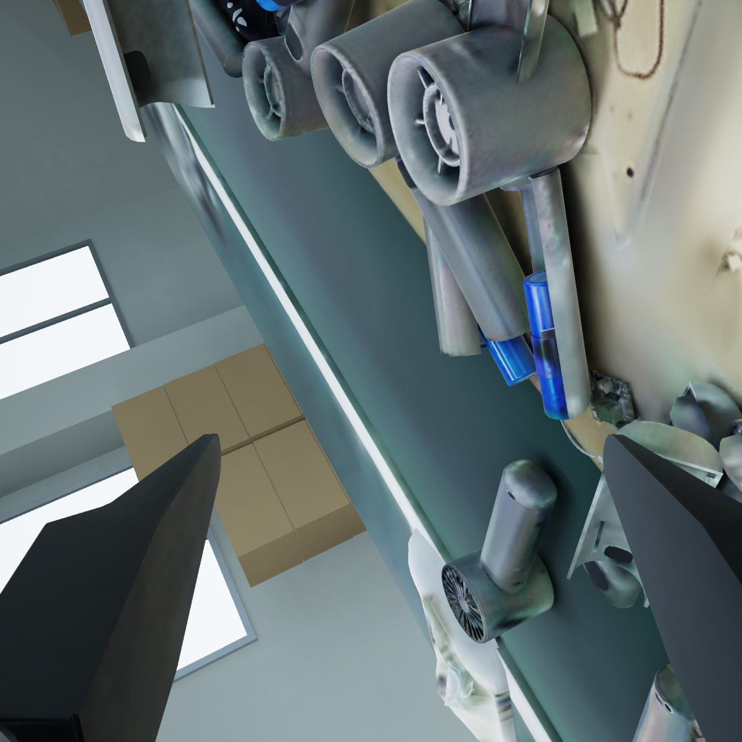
| side offset from the jaws to the open grey fan housing seen at 465,140 (m; positive means right) | 0.025 |
| end effector approach distance the open grey fan housing seen at 465,140 (m) | 0.155 |
| the grey fan seen at 493,588 lateral side relative to the gripper | right |
| the green circuit board seen at 618,406 horizontal side vs hand | right |
| fingertip-to-pixel 722,86 displacement (m; use signs: + is right and down and forward) | 0.092, -0.045, 0.122 |
